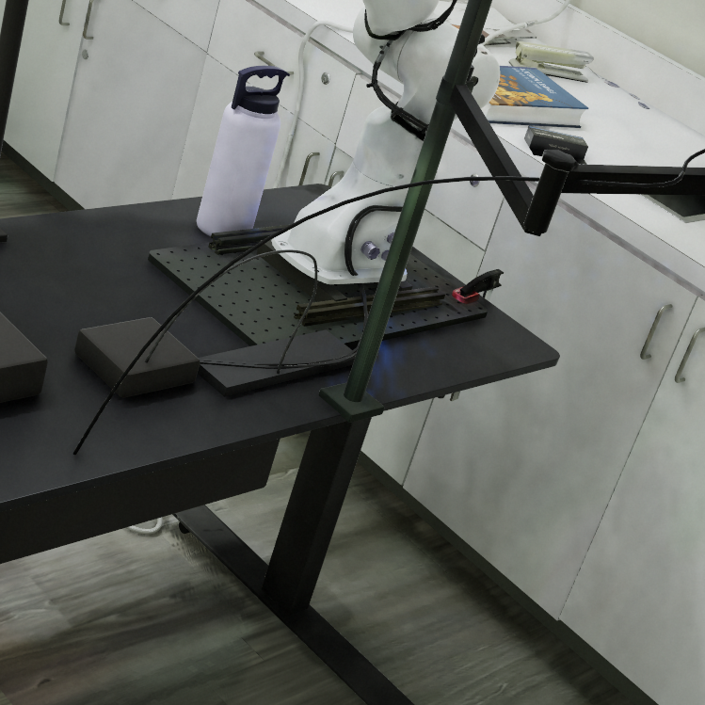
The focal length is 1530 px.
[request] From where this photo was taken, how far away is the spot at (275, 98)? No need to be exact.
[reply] 2.3 meters
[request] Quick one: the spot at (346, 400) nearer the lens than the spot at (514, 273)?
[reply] yes
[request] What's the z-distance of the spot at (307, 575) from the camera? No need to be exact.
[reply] 2.7 meters
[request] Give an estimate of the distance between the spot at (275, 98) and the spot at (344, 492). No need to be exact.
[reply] 0.7 meters
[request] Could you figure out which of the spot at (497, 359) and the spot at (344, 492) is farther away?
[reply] the spot at (344, 492)
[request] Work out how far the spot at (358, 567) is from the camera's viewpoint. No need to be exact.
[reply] 3.0 meters
